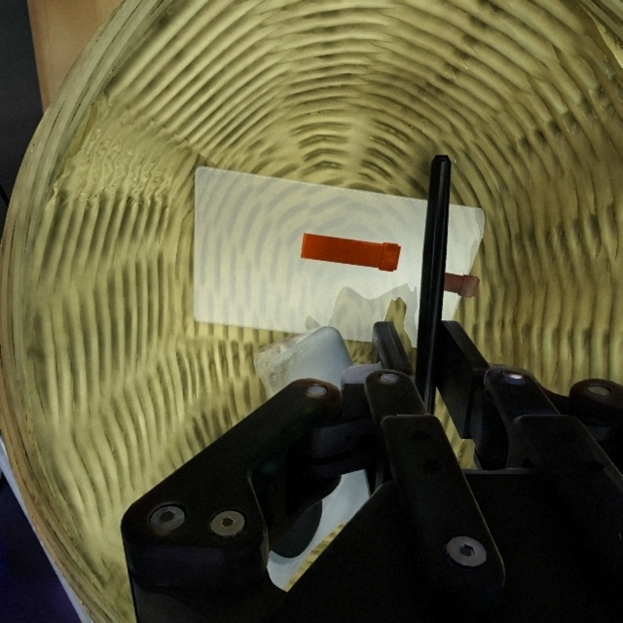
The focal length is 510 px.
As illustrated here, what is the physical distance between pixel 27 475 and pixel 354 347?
0.333ft

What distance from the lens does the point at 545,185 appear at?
137 millimetres

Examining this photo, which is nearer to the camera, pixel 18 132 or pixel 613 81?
pixel 613 81

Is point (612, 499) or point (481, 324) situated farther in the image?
point (481, 324)

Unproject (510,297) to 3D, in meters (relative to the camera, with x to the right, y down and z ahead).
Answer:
(0.064, -0.005, 0.163)

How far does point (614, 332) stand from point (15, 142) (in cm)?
120.3

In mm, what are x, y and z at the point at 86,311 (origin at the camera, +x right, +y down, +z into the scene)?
(-58, 0, 130)

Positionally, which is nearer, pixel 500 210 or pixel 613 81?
pixel 613 81

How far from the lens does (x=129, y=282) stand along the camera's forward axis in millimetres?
141

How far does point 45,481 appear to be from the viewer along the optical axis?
131mm

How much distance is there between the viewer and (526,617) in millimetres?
68

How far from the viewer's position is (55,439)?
0.132 metres

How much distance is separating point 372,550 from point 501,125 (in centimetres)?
11.0

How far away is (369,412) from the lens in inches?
4.80

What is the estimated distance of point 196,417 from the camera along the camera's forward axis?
182 mm

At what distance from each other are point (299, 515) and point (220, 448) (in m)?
0.030

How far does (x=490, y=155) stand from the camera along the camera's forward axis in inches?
5.70
